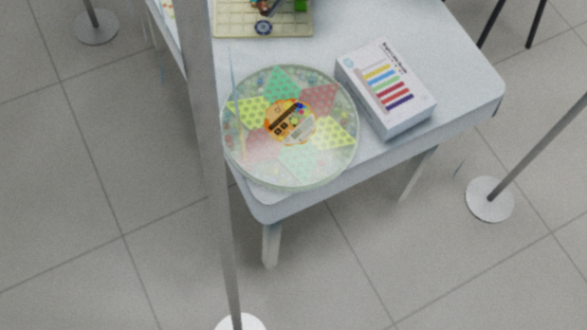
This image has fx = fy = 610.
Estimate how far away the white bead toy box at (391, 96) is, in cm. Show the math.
Real span ≈ 19.6 cm
Endpoints: (357, 48), (412, 125)
Span in the image = √((412 - 357)² + (125 - 48)²) = 95 px
Depth = focal length · real span / span in the image = 610 · 19.6 / 95 = 125.9 cm
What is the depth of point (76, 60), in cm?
213.2
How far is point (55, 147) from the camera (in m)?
1.97
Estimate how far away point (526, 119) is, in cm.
215.7
